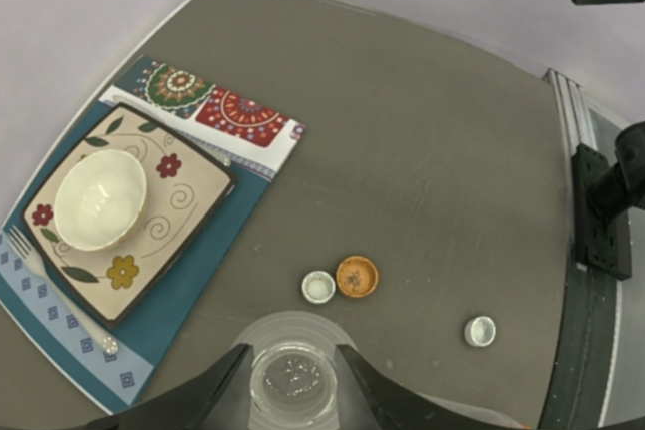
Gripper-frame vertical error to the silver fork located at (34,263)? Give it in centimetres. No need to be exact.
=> 13 down
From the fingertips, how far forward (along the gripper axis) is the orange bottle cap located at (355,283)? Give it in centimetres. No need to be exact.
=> 16
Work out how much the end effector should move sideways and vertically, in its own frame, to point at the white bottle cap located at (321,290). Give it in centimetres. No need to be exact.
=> 3 to the right, 15 down
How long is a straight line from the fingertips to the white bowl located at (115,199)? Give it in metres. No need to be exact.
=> 0.31
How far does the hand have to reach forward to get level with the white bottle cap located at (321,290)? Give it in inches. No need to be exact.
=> 6
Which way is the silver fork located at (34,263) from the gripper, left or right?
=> left
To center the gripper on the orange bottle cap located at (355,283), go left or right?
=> right
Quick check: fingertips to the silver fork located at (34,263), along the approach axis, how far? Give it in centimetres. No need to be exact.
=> 16
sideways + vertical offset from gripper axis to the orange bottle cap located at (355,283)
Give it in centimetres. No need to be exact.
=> 6 to the right, 14 down
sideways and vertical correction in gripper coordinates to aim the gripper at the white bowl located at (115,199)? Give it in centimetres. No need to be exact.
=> 20 to the left, 8 down
